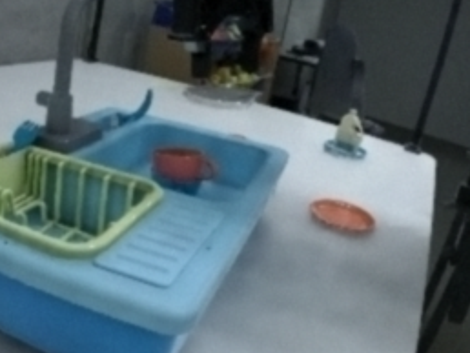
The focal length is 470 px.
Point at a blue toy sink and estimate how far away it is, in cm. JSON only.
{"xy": [166, 255], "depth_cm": 30.4}
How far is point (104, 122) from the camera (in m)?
0.598
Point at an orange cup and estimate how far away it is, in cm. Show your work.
Location: (173, 170)
Opposite edges: (153, 164), (216, 164)
Apparent span = 216 - 153 = 63 px
Physical span ≈ 6.6 cm
Depth = focal length · physical span / apparent span = 470 · 6.6 / 63 = 49.2 cm
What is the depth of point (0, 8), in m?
1.178
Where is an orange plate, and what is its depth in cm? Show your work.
Location: (339, 211)
Opposite edges: (309, 204), (373, 225)
Apparent span = √((373 - 309)² + (225 - 204)²) = 67 px
Physical span ≈ 9.8 cm
Depth = focal length · physical span / apparent span = 470 · 9.8 / 67 = 68.7 cm
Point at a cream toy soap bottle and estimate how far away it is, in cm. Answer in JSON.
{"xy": [343, 142], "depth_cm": 99.1}
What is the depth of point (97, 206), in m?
0.419
